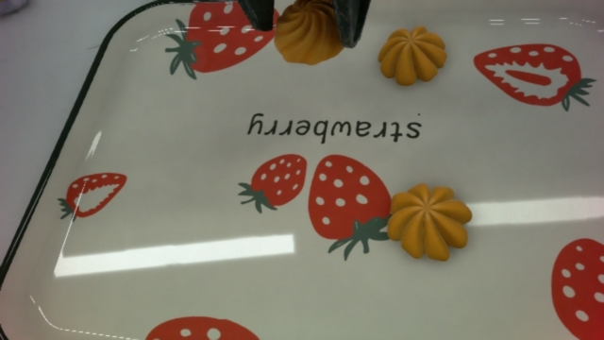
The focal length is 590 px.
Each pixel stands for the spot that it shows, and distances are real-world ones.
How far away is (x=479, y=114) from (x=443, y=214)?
7.6 cm

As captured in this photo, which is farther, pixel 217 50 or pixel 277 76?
pixel 217 50

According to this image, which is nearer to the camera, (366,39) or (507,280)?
(507,280)

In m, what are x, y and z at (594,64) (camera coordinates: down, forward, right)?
(-0.062, 0.345, 0.172)

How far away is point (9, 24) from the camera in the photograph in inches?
19.51

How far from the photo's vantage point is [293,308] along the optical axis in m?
0.31

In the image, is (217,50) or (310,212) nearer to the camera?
(310,212)

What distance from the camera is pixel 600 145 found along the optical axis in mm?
318

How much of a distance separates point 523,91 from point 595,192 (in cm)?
7.5

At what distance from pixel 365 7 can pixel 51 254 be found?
237mm

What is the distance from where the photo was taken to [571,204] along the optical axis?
30.5 centimetres

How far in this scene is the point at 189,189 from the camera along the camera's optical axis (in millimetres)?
362

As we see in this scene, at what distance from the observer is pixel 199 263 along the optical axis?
13.14 inches

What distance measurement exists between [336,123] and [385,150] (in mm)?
38

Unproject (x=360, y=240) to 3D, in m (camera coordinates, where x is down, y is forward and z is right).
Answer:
(0.038, 0.320, 0.032)

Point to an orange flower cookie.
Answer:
[429,210]

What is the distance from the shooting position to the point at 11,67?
0.47 m

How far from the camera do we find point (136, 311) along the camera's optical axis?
1.074 feet
